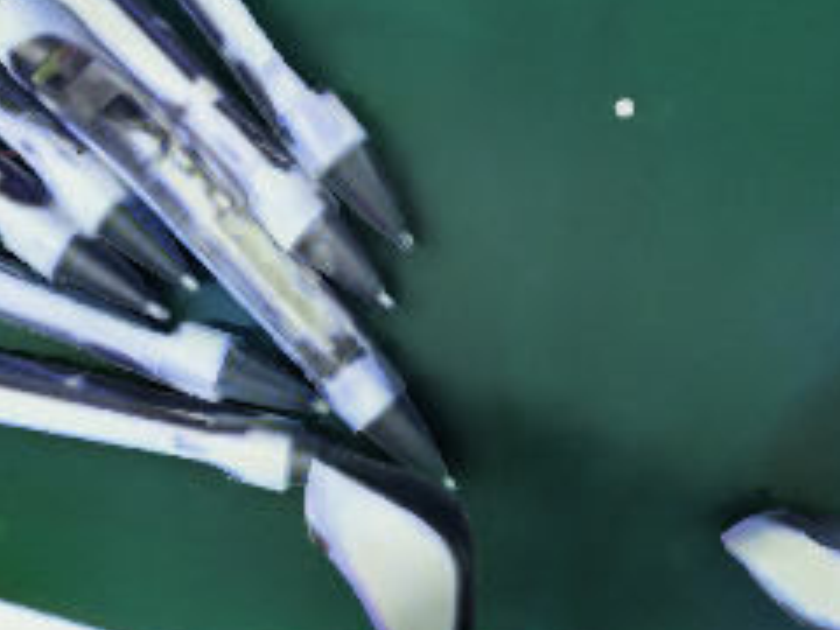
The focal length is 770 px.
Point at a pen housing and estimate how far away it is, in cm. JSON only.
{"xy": [418, 568], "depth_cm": 16.1}
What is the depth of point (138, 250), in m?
0.229
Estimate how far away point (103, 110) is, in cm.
22.6
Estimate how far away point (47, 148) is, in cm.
22.2
